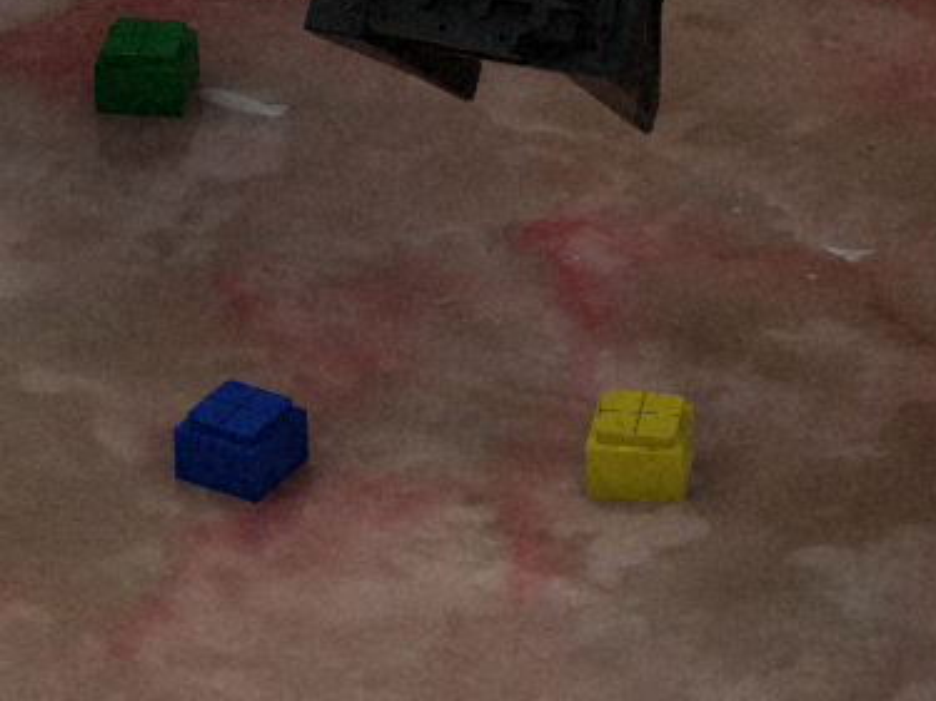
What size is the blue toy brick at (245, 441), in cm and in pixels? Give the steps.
Physical size ~ 4.4 cm
Edge pixels: (183, 421), (304, 461)
Size in pixels = sqrt((304 - 183)**2 + (461 - 421)**2) = 127 px
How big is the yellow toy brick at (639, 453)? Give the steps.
Physical size ~ 3.7 cm
Edge pixels: (636, 500), (644, 392)
Size in pixels = sqrt((644 - 636)**2 + (500 - 392)**2) = 108 px
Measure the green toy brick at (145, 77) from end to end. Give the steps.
Physical size ~ 3.6 cm
Edge pixels: (143, 116), (149, 20)
Size in pixels = sqrt((149 - 143)**2 + (116 - 20)**2) = 96 px
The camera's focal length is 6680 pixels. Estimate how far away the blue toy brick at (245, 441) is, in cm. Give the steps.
Distance = focal length * physical size / size in pixels = 6680 * 4.4 / 127 = 231.4 cm
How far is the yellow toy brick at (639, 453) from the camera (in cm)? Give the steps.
Distance = focal length * physical size / size in pixels = 6680 * 3.7 / 108 = 228.9 cm
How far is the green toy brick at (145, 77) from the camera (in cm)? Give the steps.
Distance = focal length * physical size / size in pixels = 6680 * 3.6 / 96 = 250.5 cm
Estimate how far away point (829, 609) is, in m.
2.13
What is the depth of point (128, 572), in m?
2.14
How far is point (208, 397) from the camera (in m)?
2.19
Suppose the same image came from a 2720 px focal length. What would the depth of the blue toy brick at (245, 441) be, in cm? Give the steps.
Distance = focal length * physical size / size in pixels = 2720 * 4.4 / 127 = 94.2 cm
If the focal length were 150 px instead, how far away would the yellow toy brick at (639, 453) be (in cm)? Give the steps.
Distance = focal length * physical size / size in pixels = 150 * 3.7 / 108 = 5.1 cm
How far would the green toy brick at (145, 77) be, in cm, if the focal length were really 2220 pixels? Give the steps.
Distance = focal length * physical size / size in pixels = 2220 * 3.6 / 96 = 83.2 cm
